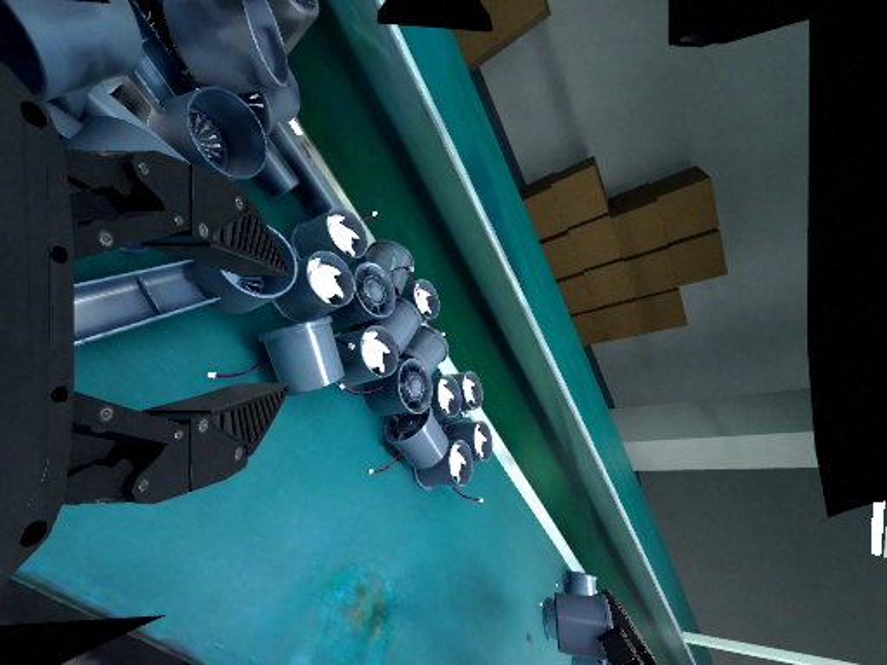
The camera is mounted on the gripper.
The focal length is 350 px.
hand-cam up/down offset from the gripper's centerline to point (142, 601): down: 0.163m
jaws-to-point (394, 381) translation: right: 0.050m, down: 0.054m, forward: 0.173m
required lateral move for point (142, 601): left
offset to point (428, 399), gripper frame: right: 0.086m, down: 0.079m, forward: 0.205m
